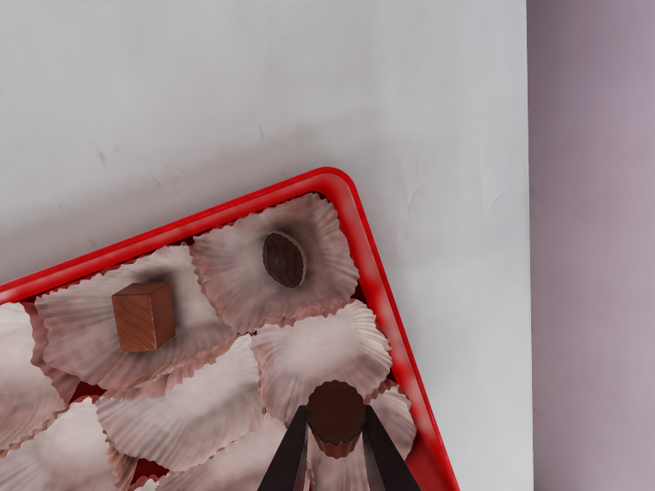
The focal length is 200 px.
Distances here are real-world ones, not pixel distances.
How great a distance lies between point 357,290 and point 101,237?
0.161m

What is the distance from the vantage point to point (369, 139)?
136mm

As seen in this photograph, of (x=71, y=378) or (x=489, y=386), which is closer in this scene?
(x=71, y=378)

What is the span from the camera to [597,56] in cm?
14.8

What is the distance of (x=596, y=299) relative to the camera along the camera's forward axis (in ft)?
0.561

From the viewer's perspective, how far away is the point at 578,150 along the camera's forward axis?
166 millimetres

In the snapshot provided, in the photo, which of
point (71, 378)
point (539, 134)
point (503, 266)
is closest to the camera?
point (71, 378)

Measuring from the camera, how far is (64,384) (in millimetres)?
101

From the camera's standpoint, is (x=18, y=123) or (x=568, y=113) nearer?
(x=18, y=123)

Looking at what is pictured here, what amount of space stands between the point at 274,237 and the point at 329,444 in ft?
0.307

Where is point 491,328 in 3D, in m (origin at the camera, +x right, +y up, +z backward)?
(0.135, -0.068, -0.168)

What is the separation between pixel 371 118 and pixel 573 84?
174 mm

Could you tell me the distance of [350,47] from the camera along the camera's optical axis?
12.7 centimetres

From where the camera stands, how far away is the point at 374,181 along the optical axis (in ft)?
0.457

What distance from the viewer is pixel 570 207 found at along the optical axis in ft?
0.581

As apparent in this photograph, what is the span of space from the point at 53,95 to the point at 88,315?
0.120 m

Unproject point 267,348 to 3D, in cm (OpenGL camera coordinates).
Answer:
(-3.9, -6.7, -13.2)

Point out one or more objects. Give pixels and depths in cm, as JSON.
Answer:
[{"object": "brown rectangular chocolate", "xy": [150, 327], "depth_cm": 10.8}, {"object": "dark brown chocolate", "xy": [339, 413], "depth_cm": 8.5}, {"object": "white paper cup", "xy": [61, 309], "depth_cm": 10.6}]
